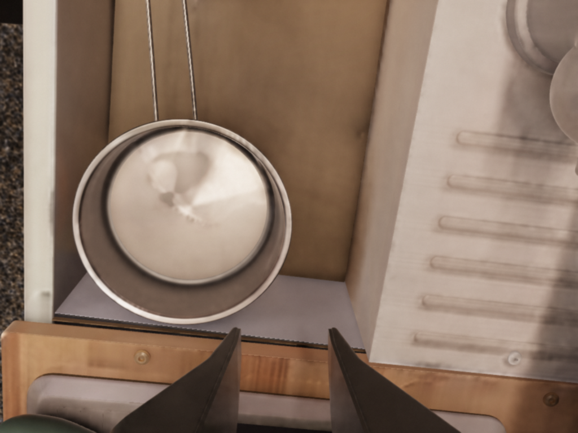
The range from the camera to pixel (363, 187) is 12.8 inches.
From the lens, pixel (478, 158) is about 9.2 inches away.
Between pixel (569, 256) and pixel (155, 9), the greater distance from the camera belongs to pixel (155, 9).
